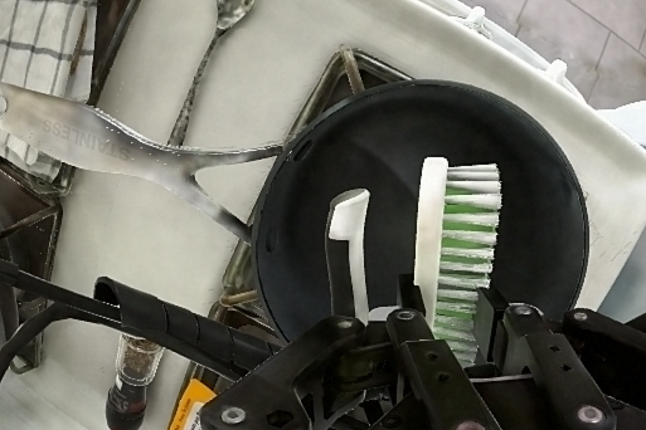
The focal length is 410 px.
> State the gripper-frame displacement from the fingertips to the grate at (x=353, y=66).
Left by 1.5 inches, up by 4.2 inches, forward by 4.2 inches.
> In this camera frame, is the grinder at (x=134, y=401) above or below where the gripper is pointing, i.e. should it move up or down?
Down.
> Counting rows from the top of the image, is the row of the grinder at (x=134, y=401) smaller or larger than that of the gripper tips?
Larger.
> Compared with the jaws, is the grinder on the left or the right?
Left.
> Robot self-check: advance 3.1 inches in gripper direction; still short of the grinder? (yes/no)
Yes.
